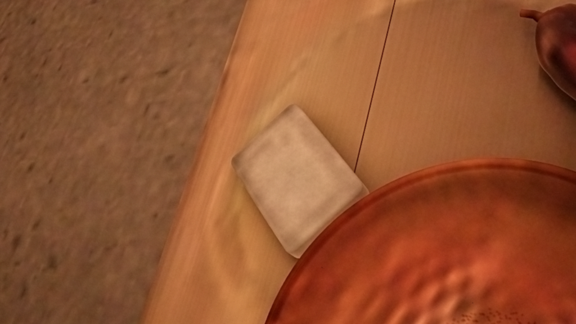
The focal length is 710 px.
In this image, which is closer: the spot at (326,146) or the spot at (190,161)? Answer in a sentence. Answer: Of the two, the spot at (326,146) and the spot at (190,161), the one nearest the camera is the spot at (326,146).
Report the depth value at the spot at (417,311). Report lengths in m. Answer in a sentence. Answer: The range from the camera to the spot at (417,311) is 0.37 m.
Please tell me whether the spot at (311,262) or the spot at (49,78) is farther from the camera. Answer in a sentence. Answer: Between the spot at (49,78) and the spot at (311,262), the one that lies farther from the camera is the spot at (49,78).
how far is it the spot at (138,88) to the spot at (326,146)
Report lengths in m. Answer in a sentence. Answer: The spot at (326,146) lies at a distance from the spot at (138,88) of about 1.07 m.
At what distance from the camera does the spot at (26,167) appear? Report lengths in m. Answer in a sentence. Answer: Along the camera's viewing axis, the spot at (26,167) is 1.55 m out.
